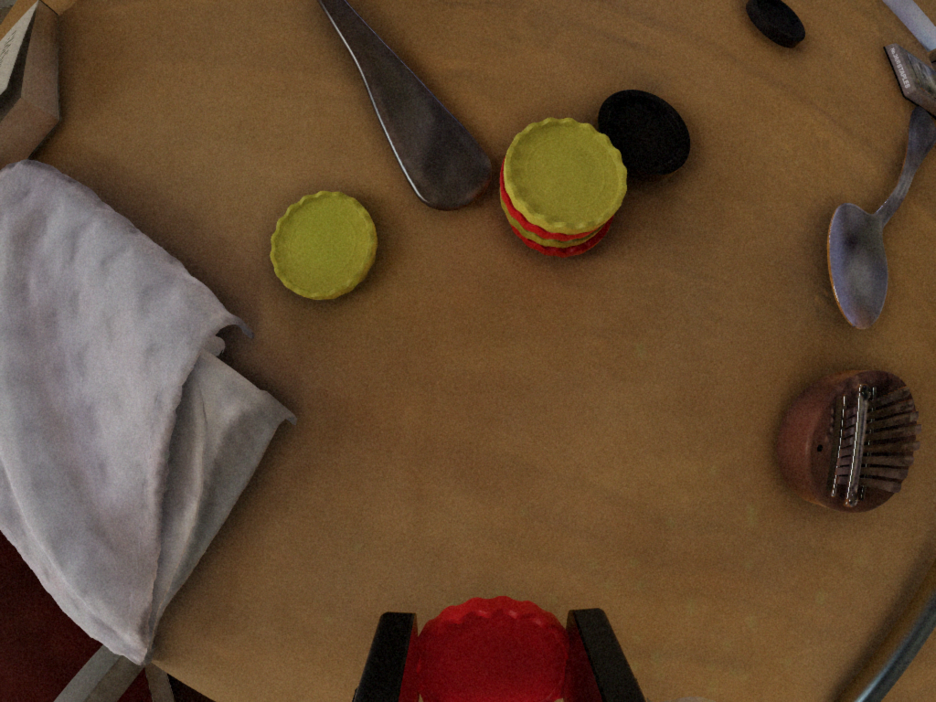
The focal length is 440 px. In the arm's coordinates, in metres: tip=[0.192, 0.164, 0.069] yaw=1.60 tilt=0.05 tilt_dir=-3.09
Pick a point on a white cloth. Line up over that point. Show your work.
White cloth: at (79, 383)
Where the gripper would land: (484, 557)
Offset right in the image ~ -0.124 m
Offset up in the image ~ 0.051 m
Image right, in the arm's axes = (cos(yaw), sin(yaw)) = (cos(1.60), sin(1.60)) = (-0.029, 1.000)
Image up, in the arm's axes = (-sin(yaw), cos(yaw)) = (-1.000, -0.029)
Move = offset right * image right + offset up * image up = -0.124 * (-0.029, 1.000) + 0.051 * (-1.000, -0.029) = (-0.047, -0.125) m
Target = tip + move = (0.192, 0.164) + (-0.047, -0.125) = (0.145, 0.039) m
Length of the move = sqrt((-0.047)**2 + (-0.125)**2) = 0.134 m
Lined up to begin with (within 0.02 m)? 0.134 >= 0.02, so no
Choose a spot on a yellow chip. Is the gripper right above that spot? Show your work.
Yellow chip: at (568, 197)
Where the gripper would land: (484, 557)
Offset right in the image ~ 0.020 m
Offset up in the image ~ 0.098 m
Image right, in the arm's axes = (cos(yaw), sin(yaw)) = (cos(1.60), sin(1.60)) = (-0.029, 1.000)
Image up, in the arm's axes = (-sin(yaw), cos(yaw)) = (-1.000, -0.029)
Move = offset right * image right + offset up * image up = 0.020 * (-0.029, 1.000) + 0.098 * (-1.000, -0.029) = (-0.099, 0.017) m
Target = tip + move = (0.192, 0.164) + (-0.099, 0.017) = (0.093, 0.181) m
Length of the move = sqrt((-0.099)**2 + 0.017**2) = 0.100 m
Lined up (within 0.02 m)? 0.100 >= 0.02, so no
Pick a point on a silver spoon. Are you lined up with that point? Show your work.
Silver spoon: at (845, 236)
Where the gripper would land: (484, 557)
Offset right in the image ~ 0.140 m
Offset up in the image ~ 0.105 m
Image right, in the arm's axes = (cos(yaw), sin(yaw)) = (cos(1.60), sin(1.60)) = (-0.029, 1.000)
Image up, in the arm's axes = (-sin(yaw), cos(yaw)) = (-1.000, -0.029)
Move = offset right * image right + offset up * image up = 0.140 * (-0.029, 1.000) + 0.105 * (-1.000, -0.029) = (-0.109, 0.137) m
Target = tip + move = (0.192, 0.164) + (-0.109, 0.137) = (0.083, 0.301) m
Length of the move = sqrt((-0.109)**2 + 0.137**2) = 0.175 m
Lined up (within 0.02 m)? 0.175 >= 0.02, so no
